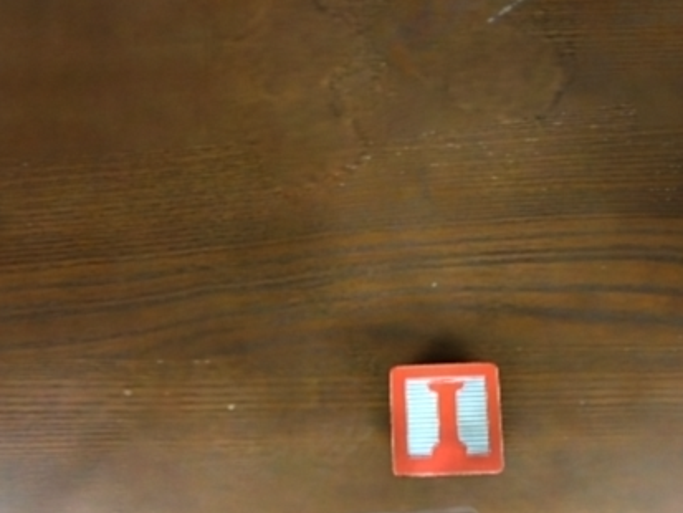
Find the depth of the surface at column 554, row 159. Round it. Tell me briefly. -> About 17 centimetres.
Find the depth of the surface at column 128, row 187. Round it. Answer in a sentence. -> I'd estimate 19 centimetres.
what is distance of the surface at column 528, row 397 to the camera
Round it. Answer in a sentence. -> The camera is 15 centimetres from the surface at column 528, row 397.
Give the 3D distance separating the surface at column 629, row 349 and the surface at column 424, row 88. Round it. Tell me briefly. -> Close to 12 centimetres.
